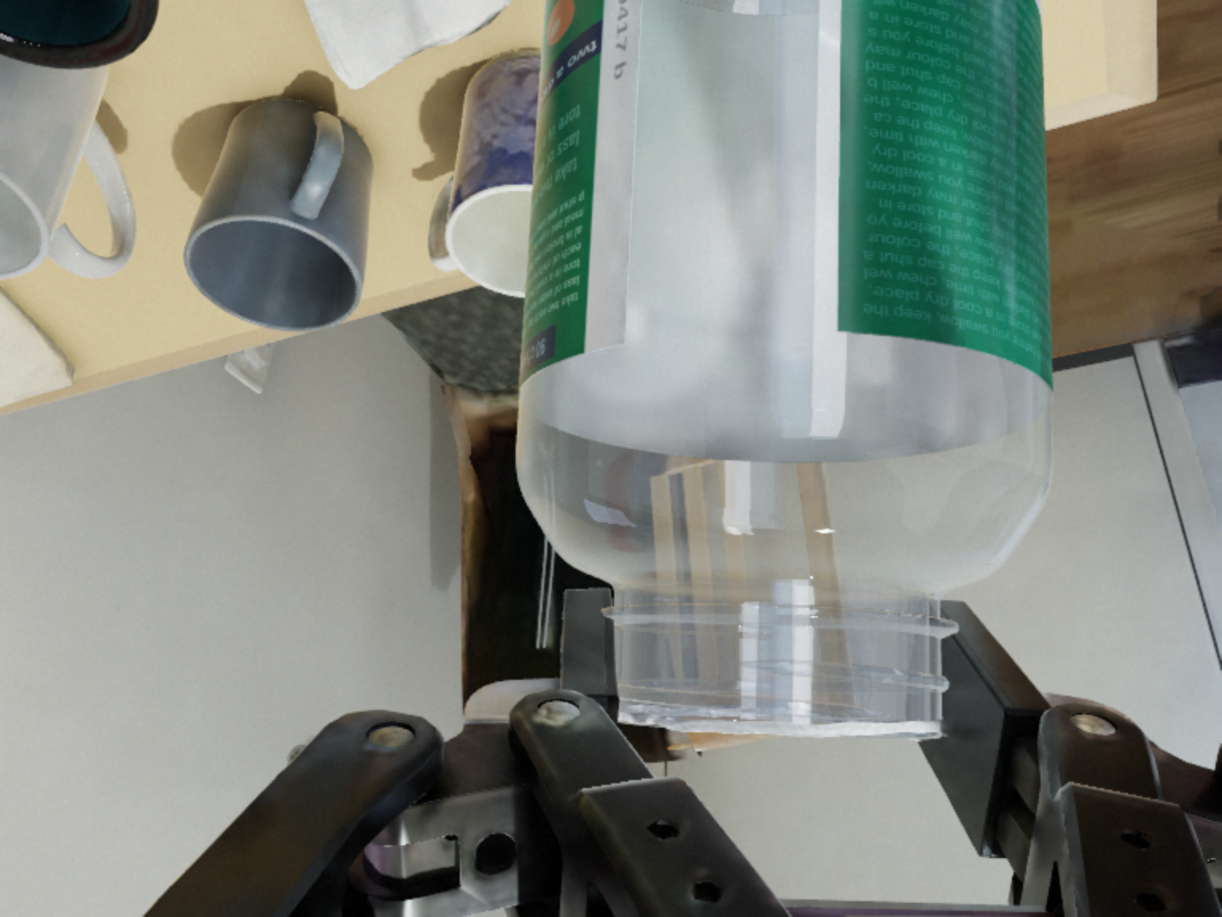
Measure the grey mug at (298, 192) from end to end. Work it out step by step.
Real span ≈ 12.2 cm
Edge pixels: (255, 324), (326, 109)
Span in the image = √((326 − 255)² + (324 − 109)²) = 226 px
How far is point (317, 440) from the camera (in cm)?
137.1
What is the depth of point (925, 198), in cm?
13.9
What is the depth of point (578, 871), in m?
0.10
